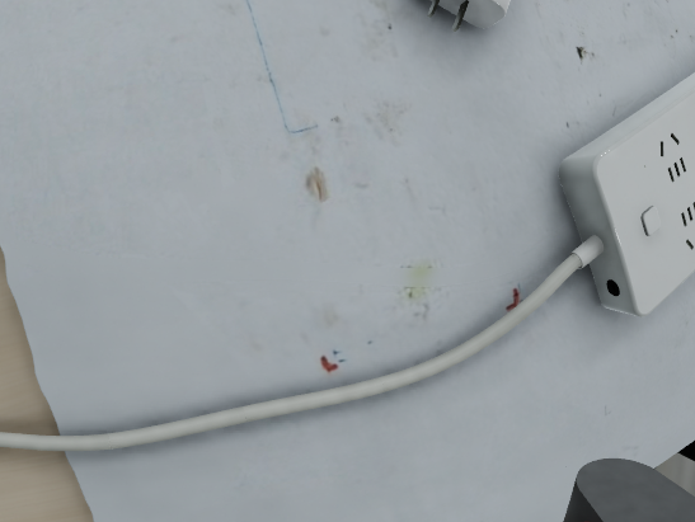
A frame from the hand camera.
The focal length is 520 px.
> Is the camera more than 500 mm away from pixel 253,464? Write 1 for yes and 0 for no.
0
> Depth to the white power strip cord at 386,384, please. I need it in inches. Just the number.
8.9
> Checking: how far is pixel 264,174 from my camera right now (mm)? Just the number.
213
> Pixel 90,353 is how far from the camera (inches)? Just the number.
7.9
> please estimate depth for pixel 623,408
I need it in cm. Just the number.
27.9
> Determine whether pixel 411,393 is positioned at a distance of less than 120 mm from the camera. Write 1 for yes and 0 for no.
0
